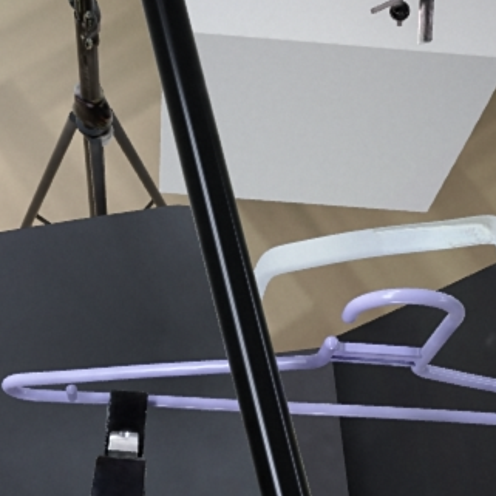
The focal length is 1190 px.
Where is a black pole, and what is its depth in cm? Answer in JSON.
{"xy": [218, 218], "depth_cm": 56.3}
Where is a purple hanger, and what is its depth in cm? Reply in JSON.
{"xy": [413, 295], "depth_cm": 50.8}
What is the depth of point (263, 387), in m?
0.539
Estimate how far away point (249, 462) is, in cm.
129.4
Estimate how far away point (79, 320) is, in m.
1.334
